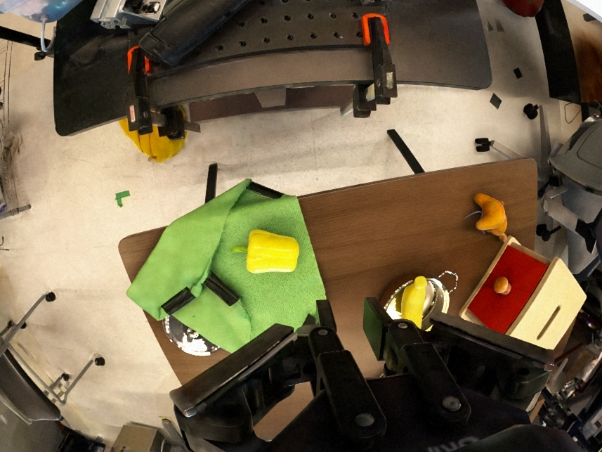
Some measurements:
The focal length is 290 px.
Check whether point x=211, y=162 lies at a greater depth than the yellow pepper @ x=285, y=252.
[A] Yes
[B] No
[A]
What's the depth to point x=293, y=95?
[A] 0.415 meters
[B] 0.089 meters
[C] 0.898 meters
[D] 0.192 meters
[C]
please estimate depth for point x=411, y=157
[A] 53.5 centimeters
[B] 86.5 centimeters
[B]
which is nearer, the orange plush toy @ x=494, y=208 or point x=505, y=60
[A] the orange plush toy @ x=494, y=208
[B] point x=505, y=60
[A]
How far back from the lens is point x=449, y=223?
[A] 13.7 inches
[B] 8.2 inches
[A]
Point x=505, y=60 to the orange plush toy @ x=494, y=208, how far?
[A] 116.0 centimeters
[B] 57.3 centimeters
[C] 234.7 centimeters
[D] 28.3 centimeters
[A]
